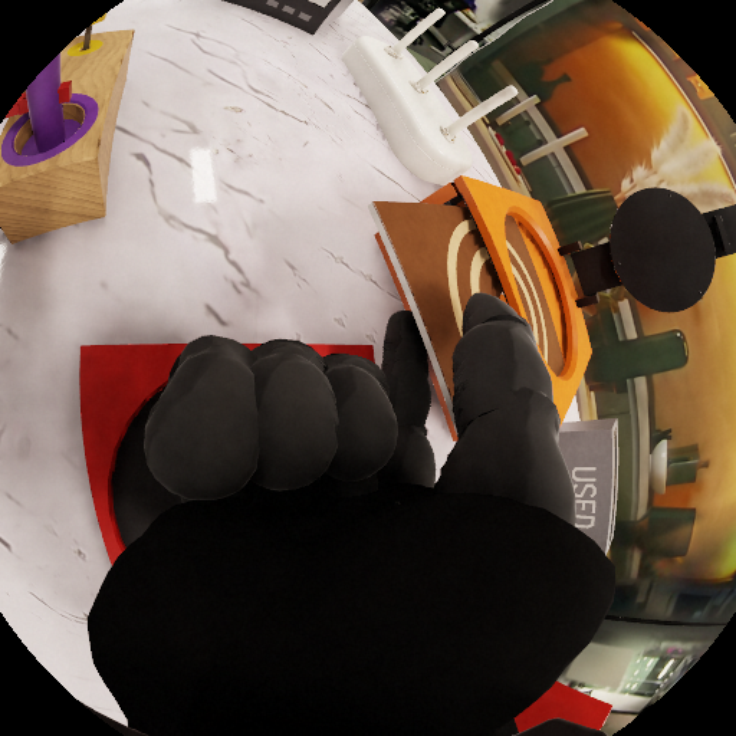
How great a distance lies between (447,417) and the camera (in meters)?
0.206

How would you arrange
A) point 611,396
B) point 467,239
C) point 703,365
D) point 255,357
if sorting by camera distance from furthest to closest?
point 611,396 > point 703,365 > point 467,239 > point 255,357

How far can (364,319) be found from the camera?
0.180m

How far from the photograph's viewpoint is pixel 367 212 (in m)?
0.196

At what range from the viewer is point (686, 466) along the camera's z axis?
393 millimetres

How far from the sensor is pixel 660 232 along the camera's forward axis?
0.144 meters

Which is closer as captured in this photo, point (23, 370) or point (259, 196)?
point (23, 370)

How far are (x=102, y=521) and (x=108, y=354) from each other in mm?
63

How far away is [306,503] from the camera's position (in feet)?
0.263

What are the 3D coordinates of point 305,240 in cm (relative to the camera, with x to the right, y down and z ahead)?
(-3.6, -7.4, 16.3)

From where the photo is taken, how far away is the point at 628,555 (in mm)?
516

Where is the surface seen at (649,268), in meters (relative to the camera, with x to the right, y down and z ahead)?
(0.228, -0.081, 0.162)

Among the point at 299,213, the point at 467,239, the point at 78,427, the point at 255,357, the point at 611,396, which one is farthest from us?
the point at 611,396

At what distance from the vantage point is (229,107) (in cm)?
13.8

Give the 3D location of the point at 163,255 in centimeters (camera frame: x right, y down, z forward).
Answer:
(-9.7, -5.3, 11.4)

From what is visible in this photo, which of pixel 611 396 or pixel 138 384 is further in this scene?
pixel 611 396

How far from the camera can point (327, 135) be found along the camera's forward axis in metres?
0.185

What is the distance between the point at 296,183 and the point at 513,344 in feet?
0.549

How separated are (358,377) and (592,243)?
2.274ft

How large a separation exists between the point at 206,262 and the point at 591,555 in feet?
0.541

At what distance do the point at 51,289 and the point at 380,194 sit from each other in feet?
0.724

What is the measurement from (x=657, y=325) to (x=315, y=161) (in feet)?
2.228

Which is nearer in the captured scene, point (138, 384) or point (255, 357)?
point (255, 357)
